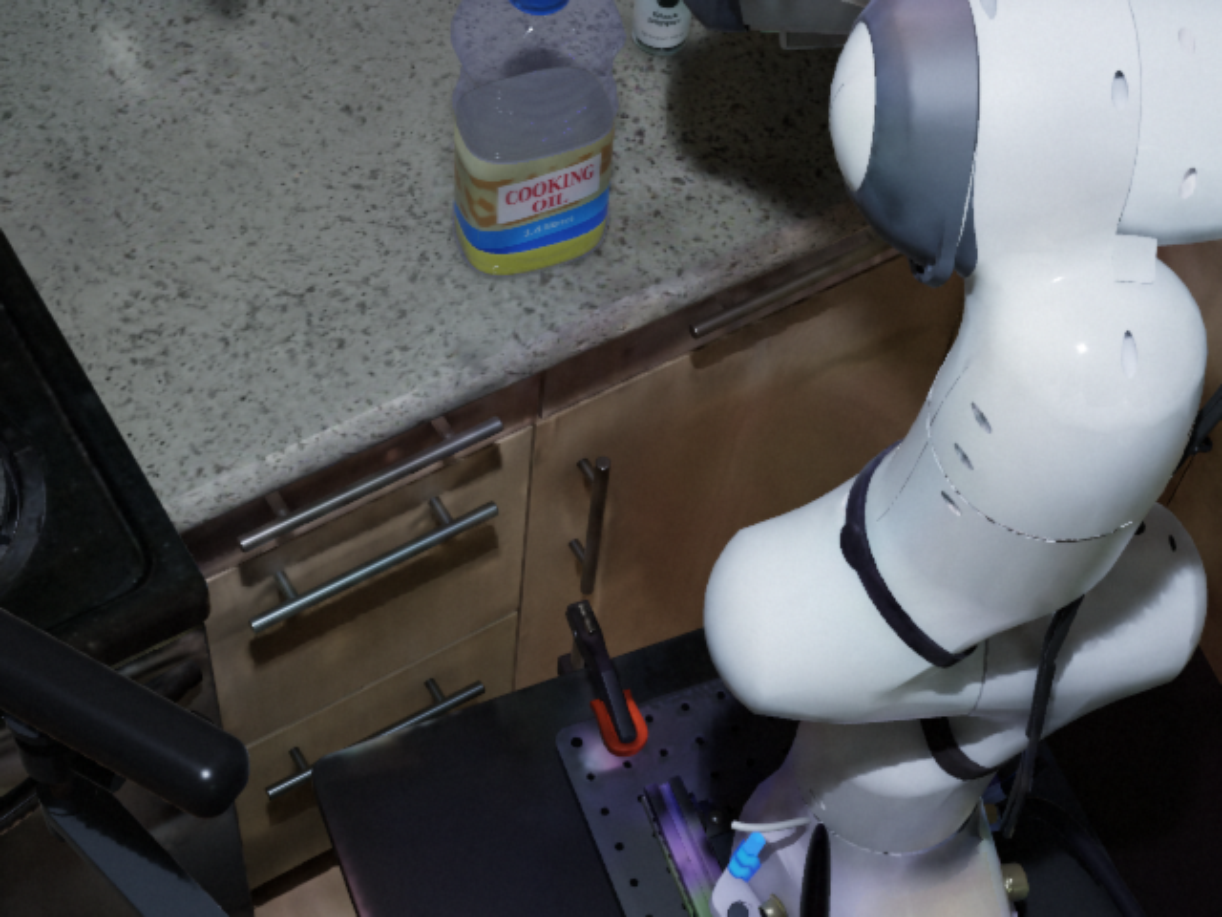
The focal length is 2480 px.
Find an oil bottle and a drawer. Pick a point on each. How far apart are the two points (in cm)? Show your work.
Oil bottle: pixel (541, 128), depth ≈ 156.1 cm
Drawer: pixel (445, 535), depth ≈ 181.7 cm
Difference across the image ≈ 27.5 cm
Depth difference = 181.7 − 156.1 = 25.6 cm
Total distance = √(difference across the image² + depth difference²) = √(27.5² + 25.6²) = 37.6 cm
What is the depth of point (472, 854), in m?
1.567
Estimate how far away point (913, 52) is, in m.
0.965
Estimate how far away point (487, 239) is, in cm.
165.2
